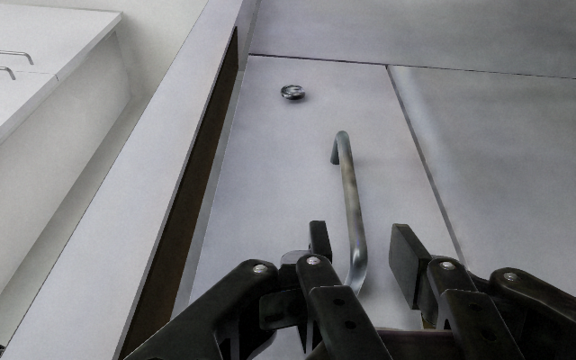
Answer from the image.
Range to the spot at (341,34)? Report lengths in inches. 16.4 in
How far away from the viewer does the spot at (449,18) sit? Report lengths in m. 0.487 m
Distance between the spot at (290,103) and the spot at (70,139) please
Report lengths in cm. 93.0 cm
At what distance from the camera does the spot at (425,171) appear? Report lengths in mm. 248 mm
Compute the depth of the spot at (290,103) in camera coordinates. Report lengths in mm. 300 mm
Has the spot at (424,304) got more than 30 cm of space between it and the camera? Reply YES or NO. NO
